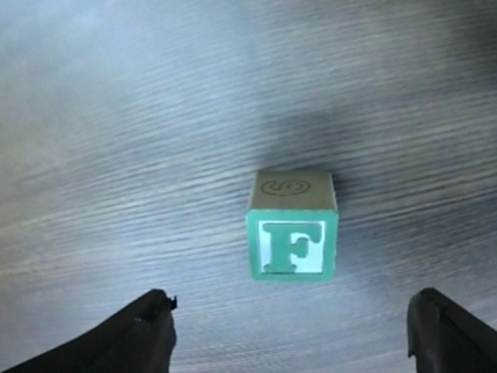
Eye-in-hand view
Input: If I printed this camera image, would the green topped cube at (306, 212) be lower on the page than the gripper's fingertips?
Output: no
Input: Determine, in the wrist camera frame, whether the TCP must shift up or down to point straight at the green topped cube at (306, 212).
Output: up
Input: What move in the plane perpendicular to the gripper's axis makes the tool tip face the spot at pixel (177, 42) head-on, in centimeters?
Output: left by 4.2, up by 6.3
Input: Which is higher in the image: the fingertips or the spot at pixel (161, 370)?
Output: the fingertips
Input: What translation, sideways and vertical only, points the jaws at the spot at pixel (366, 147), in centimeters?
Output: right by 2.7, up by 2.3
